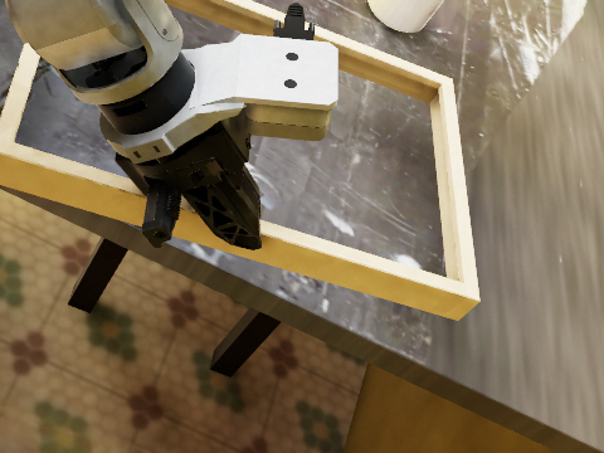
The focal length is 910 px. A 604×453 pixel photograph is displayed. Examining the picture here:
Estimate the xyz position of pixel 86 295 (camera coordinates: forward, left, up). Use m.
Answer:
(1.453, 0.345, -0.110)

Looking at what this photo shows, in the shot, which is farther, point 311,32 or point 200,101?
point 311,32

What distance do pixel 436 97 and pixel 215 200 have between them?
0.283 metres

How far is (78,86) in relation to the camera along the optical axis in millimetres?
423

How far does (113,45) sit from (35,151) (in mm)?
118

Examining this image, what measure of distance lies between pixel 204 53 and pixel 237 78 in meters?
0.034

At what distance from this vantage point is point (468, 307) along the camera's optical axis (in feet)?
1.914

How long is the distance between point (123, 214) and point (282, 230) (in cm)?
9.3

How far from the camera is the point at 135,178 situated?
47.5 cm

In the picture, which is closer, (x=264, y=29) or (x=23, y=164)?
(x=23, y=164)

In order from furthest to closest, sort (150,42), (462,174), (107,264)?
(107,264)
(462,174)
(150,42)

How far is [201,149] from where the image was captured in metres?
0.451

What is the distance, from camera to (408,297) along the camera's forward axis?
57.6cm

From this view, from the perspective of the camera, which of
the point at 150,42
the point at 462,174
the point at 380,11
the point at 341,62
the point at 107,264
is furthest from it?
the point at 107,264

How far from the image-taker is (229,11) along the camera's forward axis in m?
0.655

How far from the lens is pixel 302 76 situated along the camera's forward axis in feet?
1.439

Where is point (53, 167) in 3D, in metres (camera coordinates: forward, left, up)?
(0.490, 0.134, 0.032)

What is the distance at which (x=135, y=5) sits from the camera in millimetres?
395

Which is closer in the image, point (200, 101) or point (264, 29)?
point (200, 101)

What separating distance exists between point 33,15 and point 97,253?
1.009 metres

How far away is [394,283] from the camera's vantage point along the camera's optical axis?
565 millimetres

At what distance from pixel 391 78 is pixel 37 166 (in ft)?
1.022

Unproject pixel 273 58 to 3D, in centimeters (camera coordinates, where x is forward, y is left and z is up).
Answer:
(44.4, 1.4, 8.2)
